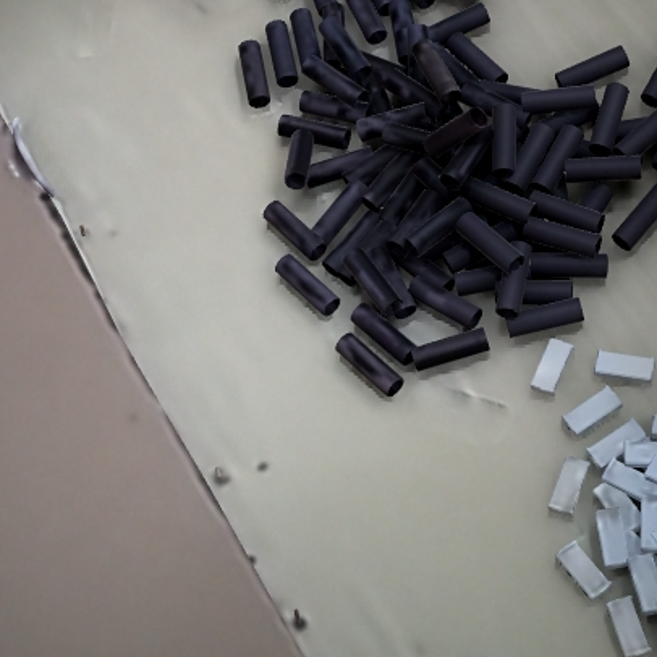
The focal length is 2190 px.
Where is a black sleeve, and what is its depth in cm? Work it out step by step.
Position in the image: (389, 382)
Opposite edges: (339, 338), (399, 391)
Apparent size = √((399 − 339)² + (391 − 338)²) = 80 px
True size ≈ 2.1 cm
Depth = focal length × true size / apparent size = 2190 × 2.1 / 80 = 57.5 cm
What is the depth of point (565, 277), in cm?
59.0
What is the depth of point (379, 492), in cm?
57.4
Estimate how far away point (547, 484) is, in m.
0.565
